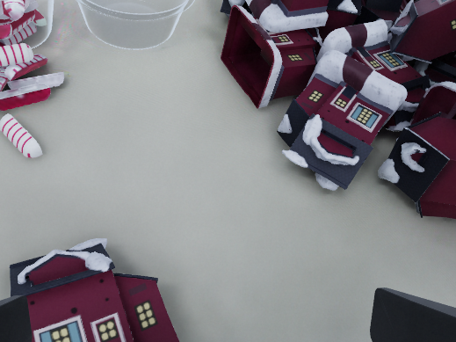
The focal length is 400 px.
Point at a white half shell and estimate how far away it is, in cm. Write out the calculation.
Location: (43, 79)
Edge pixels: (9, 87), (63, 78)
Apparent span = sqrt((63 - 9)^2 + (87 - 78)^2) = 55 px
True span: about 5.1 cm
Distance = focal length * true span / apparent span = 400 * 5.1 / 55 = 37.1 cm
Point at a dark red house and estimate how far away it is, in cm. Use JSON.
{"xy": [247, 60], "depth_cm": 47.5}
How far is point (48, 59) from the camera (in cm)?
43.0
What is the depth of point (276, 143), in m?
0.411
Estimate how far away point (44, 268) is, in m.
0.250
